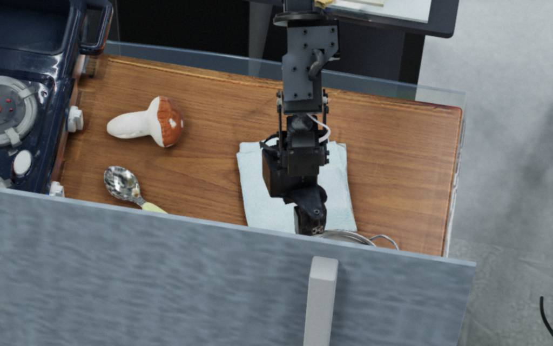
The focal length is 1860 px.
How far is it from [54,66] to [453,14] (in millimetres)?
441

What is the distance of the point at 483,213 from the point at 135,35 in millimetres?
614

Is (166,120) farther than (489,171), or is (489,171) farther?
(489,171)

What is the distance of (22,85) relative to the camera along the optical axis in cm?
189.7

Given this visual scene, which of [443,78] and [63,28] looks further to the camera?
[443,78]

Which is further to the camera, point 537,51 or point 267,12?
point 537,51

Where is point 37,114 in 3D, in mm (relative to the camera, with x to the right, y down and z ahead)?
(-243, -60, 1886)

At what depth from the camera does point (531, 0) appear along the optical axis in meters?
2.869

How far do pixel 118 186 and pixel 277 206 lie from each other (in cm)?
16.3

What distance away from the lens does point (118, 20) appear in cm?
234.2

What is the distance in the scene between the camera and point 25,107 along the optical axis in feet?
6.185

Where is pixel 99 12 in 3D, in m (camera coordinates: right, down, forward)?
(-0.250, -0.226, 2.620)

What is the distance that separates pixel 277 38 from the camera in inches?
102.56

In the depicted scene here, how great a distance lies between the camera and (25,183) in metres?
1.844

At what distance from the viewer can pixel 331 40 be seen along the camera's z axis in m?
1.661

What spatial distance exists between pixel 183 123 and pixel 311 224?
229 mm

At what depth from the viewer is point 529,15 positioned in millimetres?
2854

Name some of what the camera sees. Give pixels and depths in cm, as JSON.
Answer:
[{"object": "spoon", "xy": [125, 179], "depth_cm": 188.8}]
